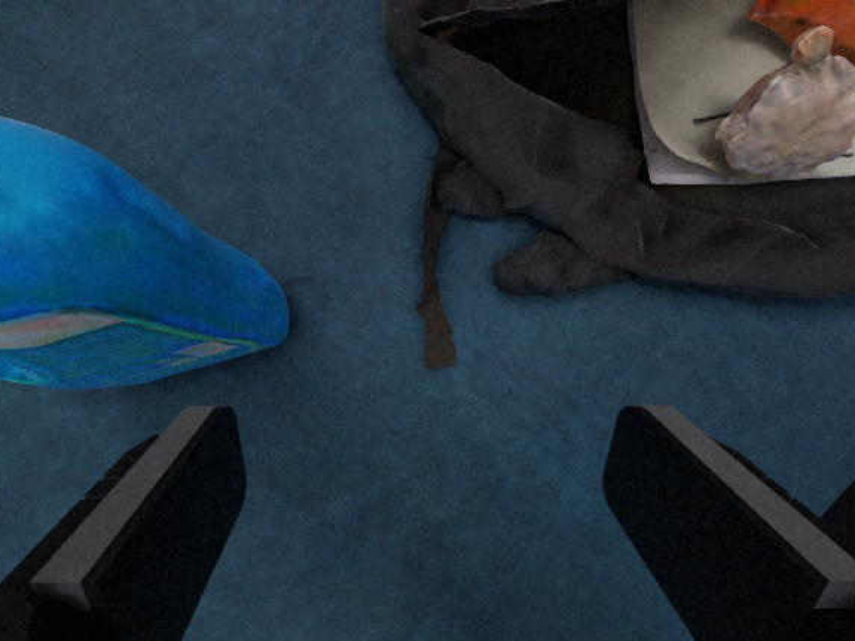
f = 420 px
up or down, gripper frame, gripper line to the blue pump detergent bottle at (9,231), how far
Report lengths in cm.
3.5 cm up

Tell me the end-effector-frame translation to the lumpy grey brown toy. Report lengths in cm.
22.0 cm right / 7.1 cm up / 19.5 cm forward

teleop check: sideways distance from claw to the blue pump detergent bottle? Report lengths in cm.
9.8 cm left

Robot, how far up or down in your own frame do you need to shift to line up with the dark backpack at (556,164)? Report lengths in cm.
5.1 cm up

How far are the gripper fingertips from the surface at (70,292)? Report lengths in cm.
roughly 10.9 cm

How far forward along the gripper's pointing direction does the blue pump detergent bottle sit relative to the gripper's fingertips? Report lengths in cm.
roughly 3.8 cm

